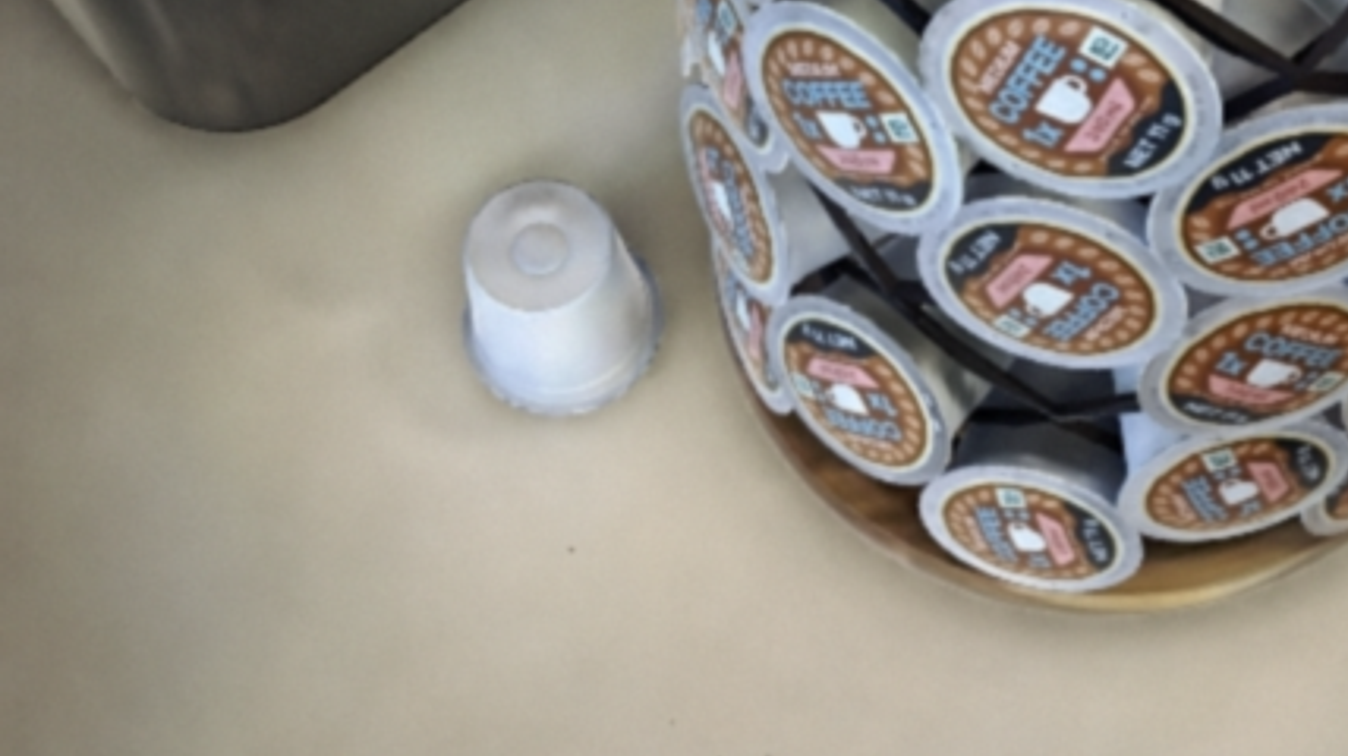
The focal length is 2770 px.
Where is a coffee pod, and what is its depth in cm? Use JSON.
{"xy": [999, 74], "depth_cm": 45.2}
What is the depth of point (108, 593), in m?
0.68
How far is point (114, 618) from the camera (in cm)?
67.7
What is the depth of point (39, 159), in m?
0.73
